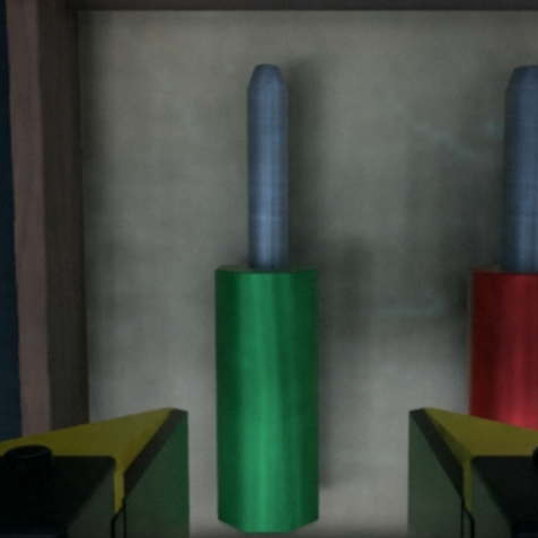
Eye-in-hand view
Operator: Measure the sideways offset of the green cylinder at pixel (283, 493) from the jaws.
Robot: Left by 0.2 centimeters
Operator: How far laterally do the gripper fingers have to travel to be aligned with the surface at (98, 208)?
Robot: Left by 3.7 centimeters
Operator: What's the along-axis gap between the gripper tips and the green cylinder at pixel (283, 493)?
Robot: Around 2.6 centimeters
Operator: the depth at the surface at (98, 208)?
Robot: Around 14.5 centimeters
Operator: How far should the fingers shift up or down, in the wrist frame, to be in line with the green cylinder at pixel (283, 493)?
Robot: Down by 1.2 centimeters
